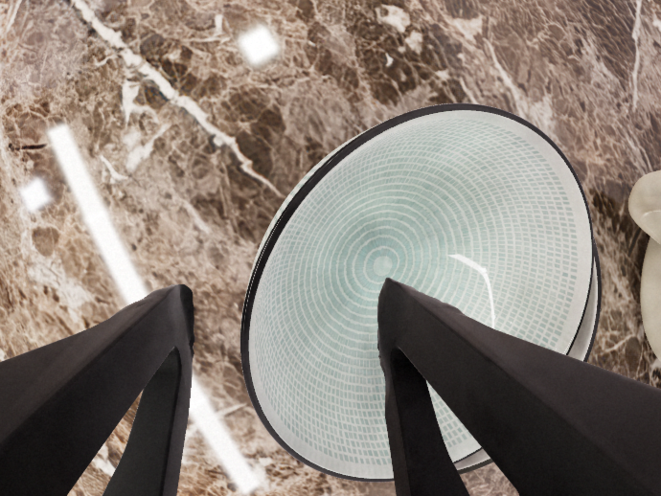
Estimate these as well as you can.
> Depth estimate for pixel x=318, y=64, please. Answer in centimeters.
19.1 cm
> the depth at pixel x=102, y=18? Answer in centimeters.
18.9 cm
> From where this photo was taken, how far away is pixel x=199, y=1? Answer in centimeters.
19.0 cm
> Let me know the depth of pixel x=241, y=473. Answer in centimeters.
19.8 cm
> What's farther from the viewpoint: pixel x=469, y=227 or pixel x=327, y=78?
pixel x=327, y=78
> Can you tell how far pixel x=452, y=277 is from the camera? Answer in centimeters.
16.6 cm
